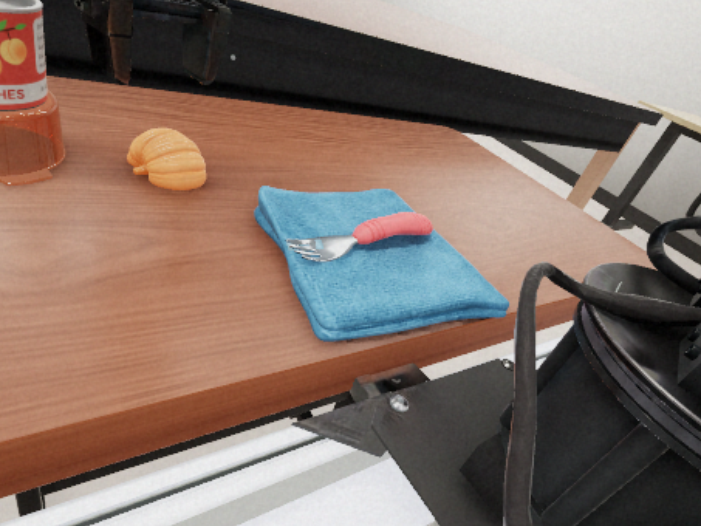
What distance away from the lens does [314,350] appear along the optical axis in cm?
24.0

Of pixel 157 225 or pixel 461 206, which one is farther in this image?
pixel 461 206

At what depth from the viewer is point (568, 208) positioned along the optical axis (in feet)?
1.901

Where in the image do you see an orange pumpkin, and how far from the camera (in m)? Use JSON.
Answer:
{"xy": [153, 147], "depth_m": 0.318}

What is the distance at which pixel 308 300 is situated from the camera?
25.7 cm

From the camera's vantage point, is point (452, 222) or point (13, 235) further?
point (452, 222)

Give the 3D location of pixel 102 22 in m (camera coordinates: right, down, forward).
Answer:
(-0.136, -0.132, 0.253)

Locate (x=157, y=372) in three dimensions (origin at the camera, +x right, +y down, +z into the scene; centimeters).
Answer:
(-8.5, 4.8, 19.9)

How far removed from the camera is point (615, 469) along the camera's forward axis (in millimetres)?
138

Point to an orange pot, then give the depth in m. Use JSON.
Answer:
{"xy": [0, 136], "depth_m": 0.265}

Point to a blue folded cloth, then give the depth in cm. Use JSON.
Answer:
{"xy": [344, 310], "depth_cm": 25.5}

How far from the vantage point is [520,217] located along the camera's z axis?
499 millimetres

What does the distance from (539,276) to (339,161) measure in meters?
0.361

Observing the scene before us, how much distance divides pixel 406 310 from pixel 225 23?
0.222m

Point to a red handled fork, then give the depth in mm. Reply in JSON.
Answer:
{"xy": [370, 226], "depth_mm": 314}

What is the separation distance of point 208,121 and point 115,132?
0.328ft

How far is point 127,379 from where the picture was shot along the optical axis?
0.192 m

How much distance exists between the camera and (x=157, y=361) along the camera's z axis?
204 millimetres

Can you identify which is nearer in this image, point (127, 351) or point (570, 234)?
point (127, 351)

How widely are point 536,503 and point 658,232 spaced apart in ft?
0.413

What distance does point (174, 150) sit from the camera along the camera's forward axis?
0.322 m
